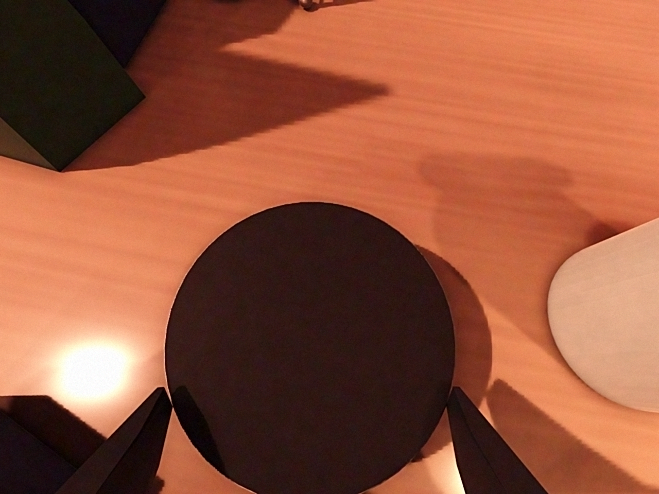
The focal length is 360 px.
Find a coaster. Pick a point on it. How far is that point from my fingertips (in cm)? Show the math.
Where the fingertips would meet: at (309, 398), depth ≈ 10.9 cm
Coaster: at (336, 319), depth ≈ 11.6 cm
Ahead = object depth - fingertip depth = 11.6 - 10.9 = 0.7 cm
Right of the fingertips ≈ 0.8 cm
Down from the fingertips ≈ -2.3 cm
Straight-line distance = √(ahead² + right² + down²) = √(0.7² + 0.8² + (-2.3)²) = 2.5 cm
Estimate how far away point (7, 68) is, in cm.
13.6
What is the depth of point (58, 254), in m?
0.168
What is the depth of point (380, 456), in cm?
10.5
